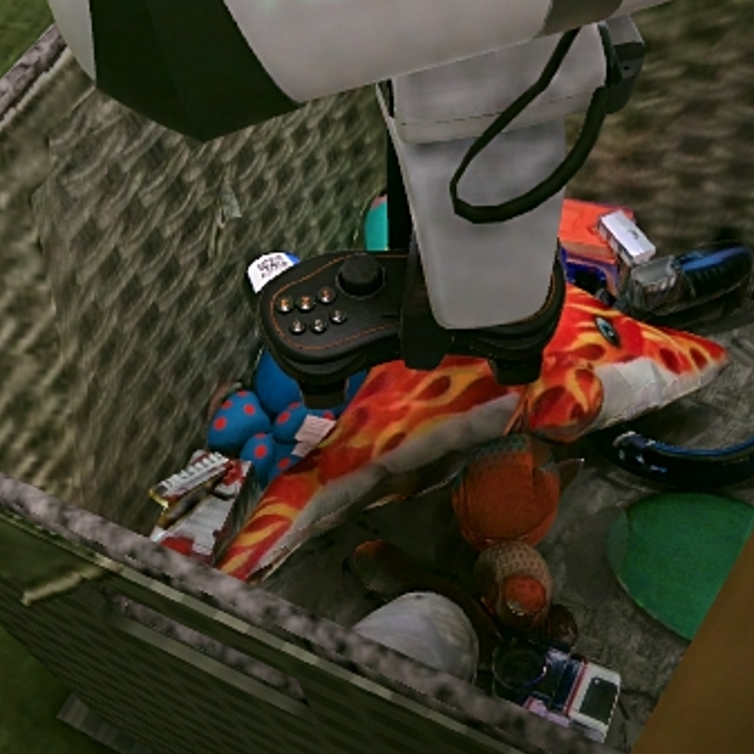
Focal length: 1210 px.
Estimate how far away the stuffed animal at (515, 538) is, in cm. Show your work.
True span ≈ 10.6 cm
Opposite edges: (513, 628), (519, 434)
Span in the image = sqrt((519 - 513)^2 + (628 - 434)^2) = 194 px
Distance from the camera = focal length * true span / span in the image = 1210 * 10.6 / 194 = 66.1 cm
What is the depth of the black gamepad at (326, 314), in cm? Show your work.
True span ≈ 7.3 cm
Opposite edges: (325, 252), (328, 409)
Span in the image = sqrt((328 - 325)^2 + (409 - 252)^2) = 157 px
Distance from the camera = focal length * true span / span in the image = 1210 * 7.3 / 157 = 56.3 cm
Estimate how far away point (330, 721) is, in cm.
39.2
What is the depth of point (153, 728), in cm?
60.7
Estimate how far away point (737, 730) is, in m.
0.093
